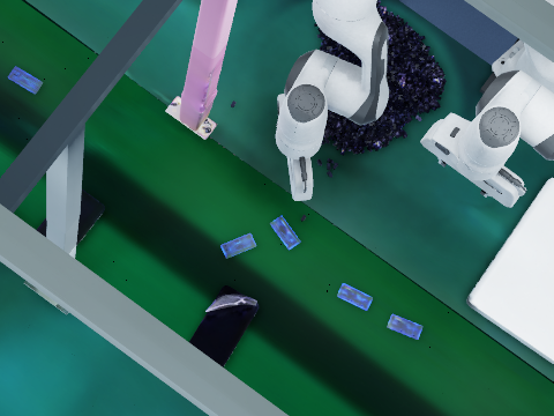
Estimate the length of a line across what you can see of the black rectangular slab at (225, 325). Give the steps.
Real size ≈ 7.9 cm
Edge pixels: (206, 314), (242, 335)
Size in the image = √((242 − 206)² + (335 − 314)²) = 42 px
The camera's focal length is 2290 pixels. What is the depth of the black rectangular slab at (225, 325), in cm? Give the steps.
Depth = focal length × real size / size in the image = 2290 × 7.9 / 42 = 430.7 cm
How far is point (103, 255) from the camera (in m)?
4.382
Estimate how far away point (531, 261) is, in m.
4.409
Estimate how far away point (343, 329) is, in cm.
437.3
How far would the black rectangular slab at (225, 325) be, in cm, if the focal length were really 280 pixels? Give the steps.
Depth = focal length × real size / size in the image = 280 × 7.9 / 42 = 52.7 cm
